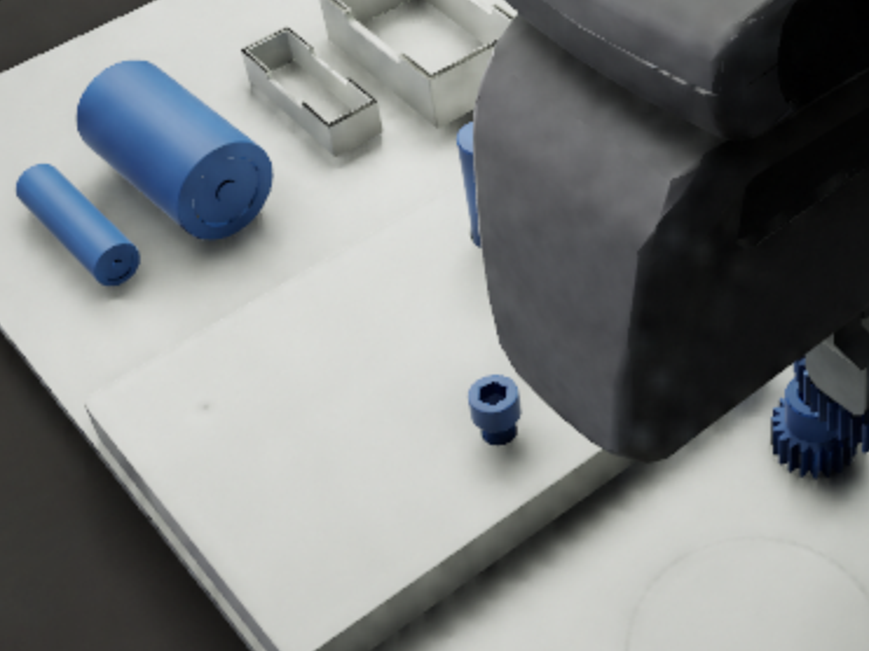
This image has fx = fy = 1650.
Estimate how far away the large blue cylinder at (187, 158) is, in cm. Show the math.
True size: about 6.6 cm
Edges: (94, 78), (254, 216)
Apparent size = sqrt((254 - 94)^2 + (216 - 78)^2) = 211 px
Depth = focal length * true size / apparent size = 1650 * 6.6 / 211 = 51.6 cm
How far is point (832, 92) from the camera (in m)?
0.250
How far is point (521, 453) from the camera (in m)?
0.415
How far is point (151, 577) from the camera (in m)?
0.418
